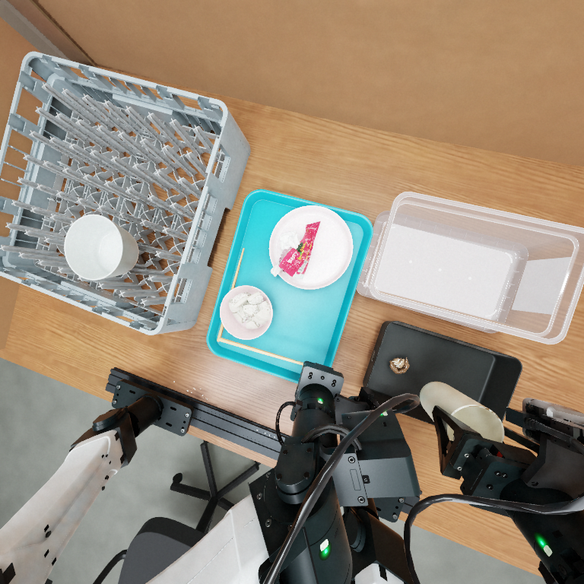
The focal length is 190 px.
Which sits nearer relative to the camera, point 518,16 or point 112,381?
point 518,16

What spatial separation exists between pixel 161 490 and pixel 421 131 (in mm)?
2276

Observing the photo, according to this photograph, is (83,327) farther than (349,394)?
Yes

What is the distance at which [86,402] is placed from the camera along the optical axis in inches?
53.87

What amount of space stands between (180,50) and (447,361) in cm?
86.4

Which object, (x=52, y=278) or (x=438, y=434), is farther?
(x=52, y=278)

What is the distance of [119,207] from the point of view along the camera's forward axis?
477 mm

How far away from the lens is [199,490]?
118.0cm

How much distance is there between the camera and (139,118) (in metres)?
0.41

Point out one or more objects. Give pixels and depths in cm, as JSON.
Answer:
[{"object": "clear plastic bin", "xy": [452, 242], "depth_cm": 40.5}, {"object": "pink bowl", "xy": [244, 334], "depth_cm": 43.2}, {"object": "red crumpled wrapper", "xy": [299, 255], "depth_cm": 40.6}, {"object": "grey dishwasher rack", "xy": [30, 217], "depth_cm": 48.9}]

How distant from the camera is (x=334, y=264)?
0.44 meters

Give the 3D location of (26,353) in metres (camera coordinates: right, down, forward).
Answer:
(-0.745, 0.172, 0.536)

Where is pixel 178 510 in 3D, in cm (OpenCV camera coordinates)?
(-78.2, 150.3, 131.1)

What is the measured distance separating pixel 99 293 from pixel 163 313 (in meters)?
0.16

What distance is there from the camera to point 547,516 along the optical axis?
16.6 centimetres

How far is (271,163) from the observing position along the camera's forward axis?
45.4 cm

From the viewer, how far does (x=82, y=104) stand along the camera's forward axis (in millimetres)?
430

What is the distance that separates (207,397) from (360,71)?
74.6cm
